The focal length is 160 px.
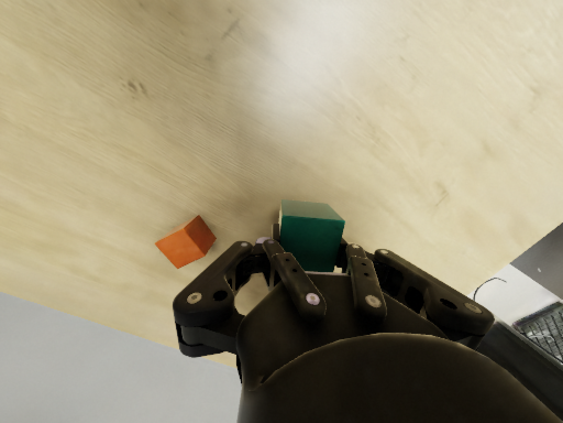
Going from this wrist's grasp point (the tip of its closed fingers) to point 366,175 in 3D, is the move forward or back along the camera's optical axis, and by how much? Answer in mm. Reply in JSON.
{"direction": "forward", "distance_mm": 28}

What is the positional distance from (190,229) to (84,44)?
19.0 centimetres

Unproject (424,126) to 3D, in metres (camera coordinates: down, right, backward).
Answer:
(-0.093, 0.157, -0.181)

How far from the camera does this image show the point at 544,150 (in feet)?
0.635

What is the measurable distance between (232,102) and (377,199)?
20.1cm

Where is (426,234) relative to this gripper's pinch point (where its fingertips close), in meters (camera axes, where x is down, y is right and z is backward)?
(0.009, 0.179, -0.059)

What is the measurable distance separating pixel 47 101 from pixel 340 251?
312mm

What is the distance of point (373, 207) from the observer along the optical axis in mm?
212

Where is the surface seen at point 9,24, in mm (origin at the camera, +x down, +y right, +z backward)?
(-161, -235, -142)

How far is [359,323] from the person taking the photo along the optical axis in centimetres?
6.6

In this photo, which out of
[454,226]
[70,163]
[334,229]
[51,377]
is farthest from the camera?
[51,377]

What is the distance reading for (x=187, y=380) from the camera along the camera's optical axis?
0.516 m

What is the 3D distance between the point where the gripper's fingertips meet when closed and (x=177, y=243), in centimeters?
13.4

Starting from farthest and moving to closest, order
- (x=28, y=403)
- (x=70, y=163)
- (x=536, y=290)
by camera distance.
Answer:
(x=536, y=290)
(x=28, y=403)
(x=70, y=163)

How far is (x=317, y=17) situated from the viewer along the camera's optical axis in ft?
0.481

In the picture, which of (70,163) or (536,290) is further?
(536,290)

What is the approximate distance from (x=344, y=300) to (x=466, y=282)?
33.2 centimetres

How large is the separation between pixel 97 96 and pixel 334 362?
0.272 meters

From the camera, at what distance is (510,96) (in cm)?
17.3

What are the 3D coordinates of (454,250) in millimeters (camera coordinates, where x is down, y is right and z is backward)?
(57, 252, -240)

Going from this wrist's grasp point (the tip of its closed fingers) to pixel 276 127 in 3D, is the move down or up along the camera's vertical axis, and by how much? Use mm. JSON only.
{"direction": "up", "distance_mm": 113}

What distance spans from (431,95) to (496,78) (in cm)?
6.5

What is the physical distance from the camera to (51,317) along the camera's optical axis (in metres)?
0.479

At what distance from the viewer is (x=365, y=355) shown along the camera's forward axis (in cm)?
3.2

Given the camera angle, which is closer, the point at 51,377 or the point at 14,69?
the point at 14,69

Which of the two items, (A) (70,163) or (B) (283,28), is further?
(A) (70,163)

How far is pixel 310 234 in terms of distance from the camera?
0.130 m
